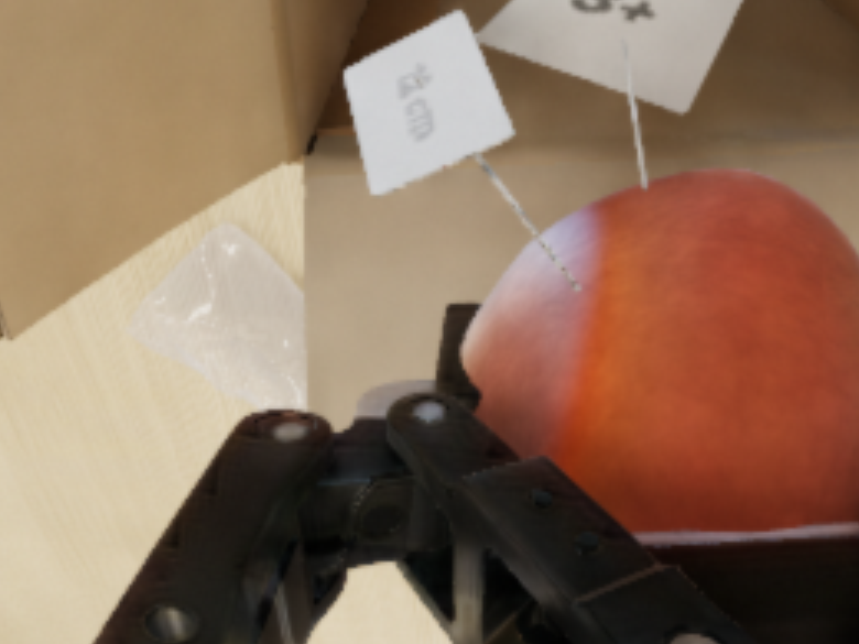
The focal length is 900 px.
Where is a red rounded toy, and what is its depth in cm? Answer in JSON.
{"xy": [698, 417], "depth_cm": 11.1}
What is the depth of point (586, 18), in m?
0.130
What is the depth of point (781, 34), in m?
0.323
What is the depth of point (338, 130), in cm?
26.9
